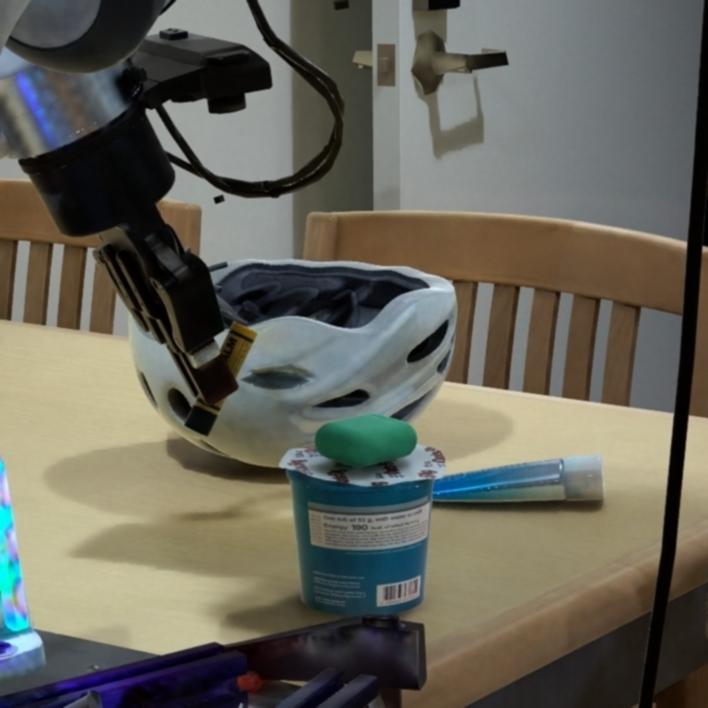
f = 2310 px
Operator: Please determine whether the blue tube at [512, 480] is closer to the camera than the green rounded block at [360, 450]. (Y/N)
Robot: N
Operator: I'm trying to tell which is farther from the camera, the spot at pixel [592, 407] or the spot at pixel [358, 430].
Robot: The spot at pixel [592, 407] is deeper.
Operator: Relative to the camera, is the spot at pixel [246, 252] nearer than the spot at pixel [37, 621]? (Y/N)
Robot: N
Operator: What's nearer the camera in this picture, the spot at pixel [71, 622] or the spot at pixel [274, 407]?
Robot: It's the spot at pixel [71, 622].
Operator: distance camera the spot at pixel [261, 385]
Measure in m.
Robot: Maybe 1.58 m.
